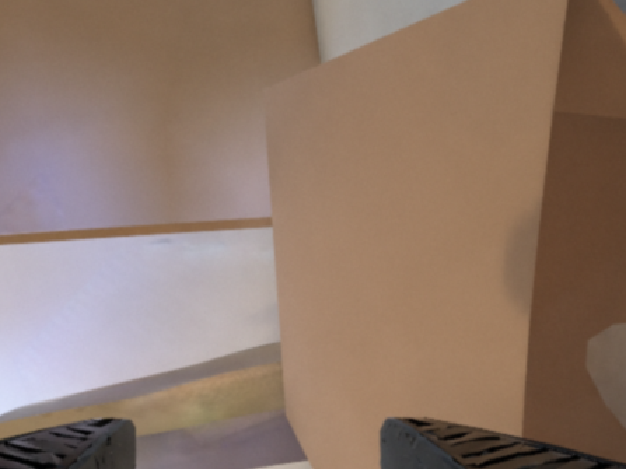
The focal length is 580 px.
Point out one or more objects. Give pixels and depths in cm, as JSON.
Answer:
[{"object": "brown paper bag", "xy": [32, 129], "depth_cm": 42.6}]

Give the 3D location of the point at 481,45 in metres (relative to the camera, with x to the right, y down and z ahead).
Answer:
(0.035, -0.039, 0.125)

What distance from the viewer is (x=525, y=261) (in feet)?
0.360

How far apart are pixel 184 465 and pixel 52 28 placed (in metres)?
0.346

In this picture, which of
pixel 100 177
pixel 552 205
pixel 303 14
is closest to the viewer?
pixel 552 205

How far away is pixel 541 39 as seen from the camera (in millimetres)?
107

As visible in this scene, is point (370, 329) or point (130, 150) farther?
point (130, 150)

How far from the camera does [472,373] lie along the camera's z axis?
12.8 cm

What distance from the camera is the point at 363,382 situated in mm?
205

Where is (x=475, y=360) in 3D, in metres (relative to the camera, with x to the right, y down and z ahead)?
(0.033, 0.026, 0.127)

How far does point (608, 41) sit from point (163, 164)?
1.229 feet

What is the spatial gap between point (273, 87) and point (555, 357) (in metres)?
0.192

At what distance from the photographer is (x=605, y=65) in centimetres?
11.9

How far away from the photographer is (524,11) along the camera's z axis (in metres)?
0.111

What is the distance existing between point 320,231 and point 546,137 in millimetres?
148

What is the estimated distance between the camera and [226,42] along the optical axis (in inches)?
18.41

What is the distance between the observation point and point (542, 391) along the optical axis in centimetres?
23.2

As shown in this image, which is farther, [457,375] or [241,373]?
[241,373]
